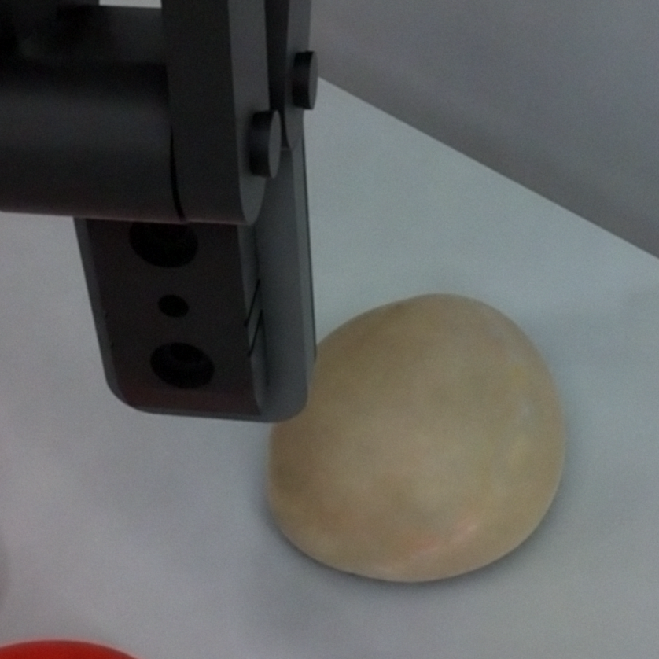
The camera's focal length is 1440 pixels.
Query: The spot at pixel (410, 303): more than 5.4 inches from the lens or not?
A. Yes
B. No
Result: A
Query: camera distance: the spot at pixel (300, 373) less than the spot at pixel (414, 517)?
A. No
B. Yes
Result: B
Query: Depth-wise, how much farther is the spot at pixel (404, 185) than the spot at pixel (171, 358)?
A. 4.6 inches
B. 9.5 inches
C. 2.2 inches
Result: B
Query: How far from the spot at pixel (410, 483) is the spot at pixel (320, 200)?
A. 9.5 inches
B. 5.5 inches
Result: B
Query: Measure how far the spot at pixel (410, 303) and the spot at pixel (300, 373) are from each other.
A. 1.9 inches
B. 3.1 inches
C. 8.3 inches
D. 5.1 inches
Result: D
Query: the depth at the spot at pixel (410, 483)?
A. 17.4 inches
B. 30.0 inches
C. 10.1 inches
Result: C
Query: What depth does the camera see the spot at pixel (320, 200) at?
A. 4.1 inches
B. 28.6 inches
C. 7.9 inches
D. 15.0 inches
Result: D
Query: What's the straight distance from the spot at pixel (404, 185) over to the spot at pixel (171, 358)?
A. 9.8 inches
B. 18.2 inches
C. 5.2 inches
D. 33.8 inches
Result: A
